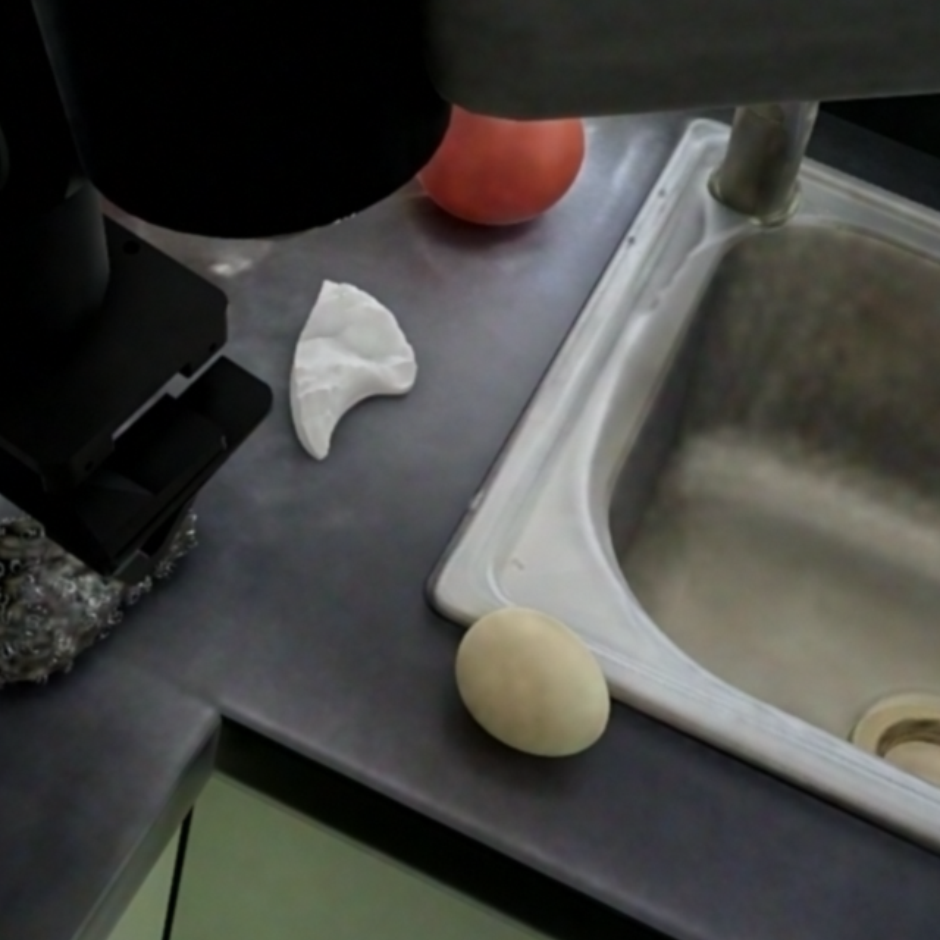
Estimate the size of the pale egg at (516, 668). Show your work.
Real size ≈ 5.4 cm
Opposite edges: (473, 625), (591, 743)
Size in the image = √((591 - 473)² + (743 - 625)²) = 167 px
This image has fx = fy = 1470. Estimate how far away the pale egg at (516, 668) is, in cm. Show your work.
Depth = focal length · real size / size in the image = 1470 · 5.4 / 167 = 47.5 cm
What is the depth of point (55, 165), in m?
0.254
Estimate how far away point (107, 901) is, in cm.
43.9
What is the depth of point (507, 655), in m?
0.474
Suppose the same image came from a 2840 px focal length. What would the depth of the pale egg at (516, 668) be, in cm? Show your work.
Depth = focal length · real size / size in the image = 2840 · 5.4 / 167 = 91.8 cm
